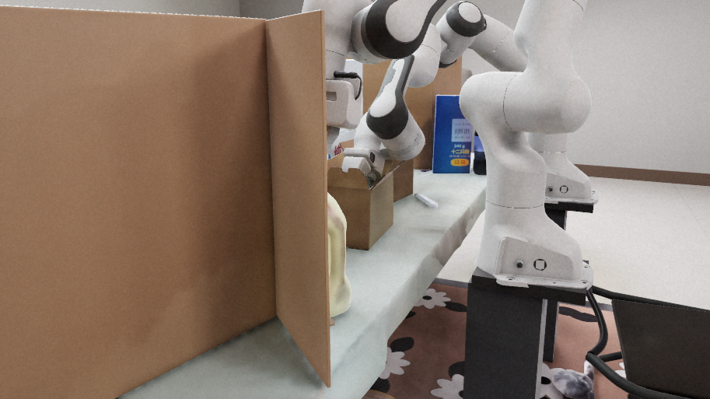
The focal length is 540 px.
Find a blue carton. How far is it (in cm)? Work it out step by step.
Location: (452, 131)
Endpoints: (451, 173), (455, 94)
Size in pixels = √((455 - 451)² + (173 - 94)²) = 79 px
Actual size ≈ 28.9 cm
Depth = focal length · actual size / size in pixels = 540 · 28.9 / 79 = 197.5 cm
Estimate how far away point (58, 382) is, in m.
0.642
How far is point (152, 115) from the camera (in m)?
0.689
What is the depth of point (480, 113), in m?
1.022
